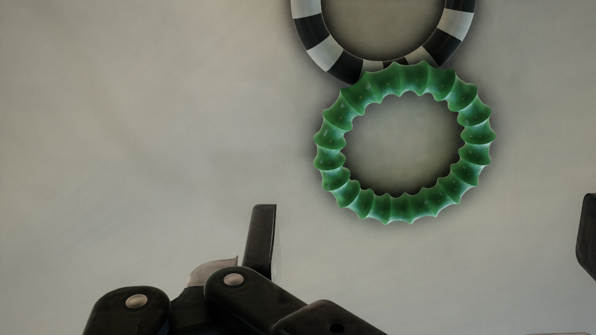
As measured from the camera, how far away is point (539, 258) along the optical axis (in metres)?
0.222

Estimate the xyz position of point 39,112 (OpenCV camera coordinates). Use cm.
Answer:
(-9.4, -2.0, 20.1)

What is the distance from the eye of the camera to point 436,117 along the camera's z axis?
20.2cm

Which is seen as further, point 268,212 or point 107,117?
point 107,117

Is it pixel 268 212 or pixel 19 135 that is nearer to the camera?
pixel 268 212

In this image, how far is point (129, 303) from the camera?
0.105 metres

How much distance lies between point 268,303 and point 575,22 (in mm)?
154

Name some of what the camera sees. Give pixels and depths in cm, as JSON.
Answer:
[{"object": "green ring", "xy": [482, 134], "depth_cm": 18.9}]

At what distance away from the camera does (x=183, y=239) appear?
0.720ft

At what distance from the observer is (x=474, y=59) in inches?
7.64

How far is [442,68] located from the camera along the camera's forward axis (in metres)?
0.195

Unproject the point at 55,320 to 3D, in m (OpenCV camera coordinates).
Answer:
(-0.103, 0.065, 0.233)

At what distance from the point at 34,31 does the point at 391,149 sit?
0.439 ft

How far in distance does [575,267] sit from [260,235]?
0.154 m

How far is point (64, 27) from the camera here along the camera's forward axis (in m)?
0.190

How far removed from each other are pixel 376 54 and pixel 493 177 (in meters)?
0.066

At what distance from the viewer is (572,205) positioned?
21.4 cm

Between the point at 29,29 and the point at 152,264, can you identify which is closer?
the point at 29,29
